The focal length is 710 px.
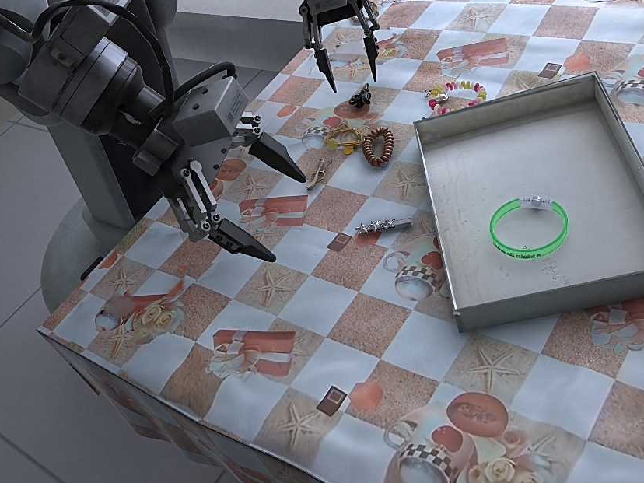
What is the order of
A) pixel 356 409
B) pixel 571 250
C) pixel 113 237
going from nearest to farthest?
pixel 356 409, pixel 571 250, pixel 113 237

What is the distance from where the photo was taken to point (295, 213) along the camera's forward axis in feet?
2.876

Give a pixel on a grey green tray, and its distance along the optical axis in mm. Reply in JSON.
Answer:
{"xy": [544, 146], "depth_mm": 815}

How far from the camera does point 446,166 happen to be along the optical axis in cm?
84.4

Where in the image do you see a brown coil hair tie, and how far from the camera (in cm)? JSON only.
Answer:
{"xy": [386, 149], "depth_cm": 88.2}

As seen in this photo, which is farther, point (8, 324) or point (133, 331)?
point (8, 324)

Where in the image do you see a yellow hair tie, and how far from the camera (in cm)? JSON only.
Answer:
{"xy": [349, 146], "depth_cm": 92.4}

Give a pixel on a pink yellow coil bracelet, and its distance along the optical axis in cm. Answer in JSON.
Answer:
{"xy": [481, 95], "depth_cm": 90.1}

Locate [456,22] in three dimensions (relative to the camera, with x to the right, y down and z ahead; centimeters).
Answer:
(19.7, -32.0, 103.4)

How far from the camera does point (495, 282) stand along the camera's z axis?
708 millimetres

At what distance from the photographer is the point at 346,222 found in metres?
0.837

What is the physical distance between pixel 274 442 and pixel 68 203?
154.0cm

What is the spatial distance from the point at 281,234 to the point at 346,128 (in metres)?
0.191

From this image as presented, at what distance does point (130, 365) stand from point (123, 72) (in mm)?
364

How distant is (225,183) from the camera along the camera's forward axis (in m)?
0.963

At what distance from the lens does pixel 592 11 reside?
93.6 centimetres

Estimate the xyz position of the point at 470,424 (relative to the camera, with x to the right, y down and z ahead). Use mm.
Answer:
(129, 159, 612)

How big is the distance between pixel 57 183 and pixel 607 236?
5.798 ft

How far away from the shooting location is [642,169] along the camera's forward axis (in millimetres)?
706

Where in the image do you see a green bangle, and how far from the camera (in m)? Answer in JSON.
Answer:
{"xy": [548, 248], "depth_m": 0.702}

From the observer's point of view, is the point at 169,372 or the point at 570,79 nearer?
the point at 169,372

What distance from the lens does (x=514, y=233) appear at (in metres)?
0.743

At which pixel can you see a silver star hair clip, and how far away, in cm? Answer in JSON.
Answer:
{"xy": [407, 222], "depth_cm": 79.7}
